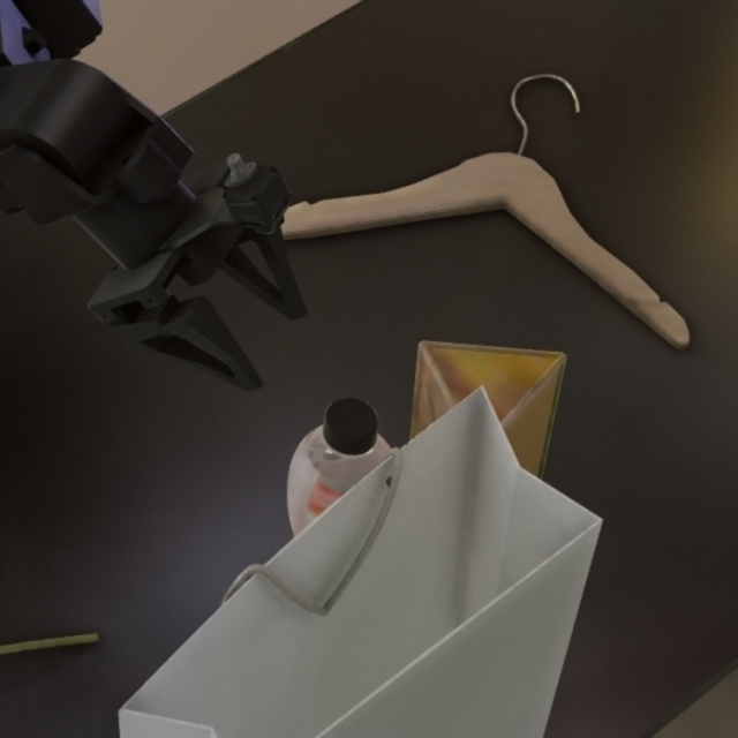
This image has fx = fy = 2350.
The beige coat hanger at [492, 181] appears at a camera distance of one hundred seventy-three centimetres.
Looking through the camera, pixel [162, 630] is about one hundred fifty-one centimetres away.
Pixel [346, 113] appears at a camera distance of one hundred seventy-eight centimetres.
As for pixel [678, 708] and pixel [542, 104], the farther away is pixel [542, 104].
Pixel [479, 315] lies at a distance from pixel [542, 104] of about twenty-one centimetres.
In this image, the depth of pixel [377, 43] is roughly one hundred eighty-two centimetres.
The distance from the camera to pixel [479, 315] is one hundred sixty-seven centimetres.
